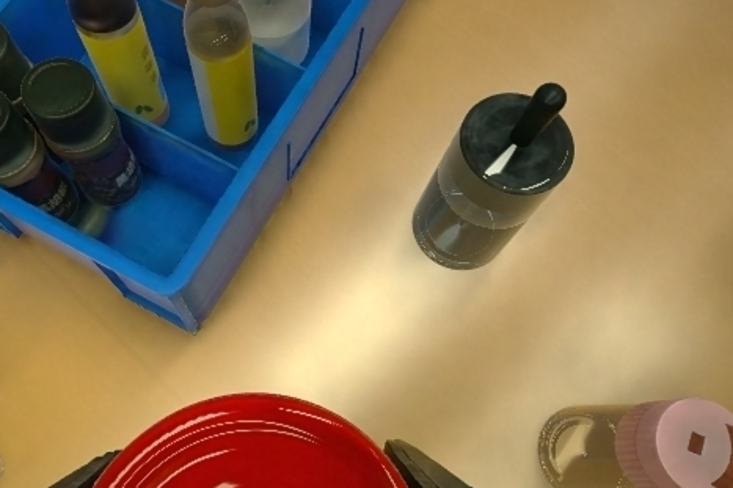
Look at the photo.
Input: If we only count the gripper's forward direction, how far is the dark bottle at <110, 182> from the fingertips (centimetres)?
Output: 24.6 centimetres.
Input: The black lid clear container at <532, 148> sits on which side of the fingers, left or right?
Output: Right, that's it.
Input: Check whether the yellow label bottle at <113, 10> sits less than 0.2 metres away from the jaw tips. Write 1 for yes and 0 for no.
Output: 0
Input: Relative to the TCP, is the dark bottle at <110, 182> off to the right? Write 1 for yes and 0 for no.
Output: 0
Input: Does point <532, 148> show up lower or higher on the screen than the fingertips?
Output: In the 2D image, point <532, 148> appears higher than the fingertips.
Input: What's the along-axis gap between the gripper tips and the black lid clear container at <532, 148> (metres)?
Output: 0.184 metres more.
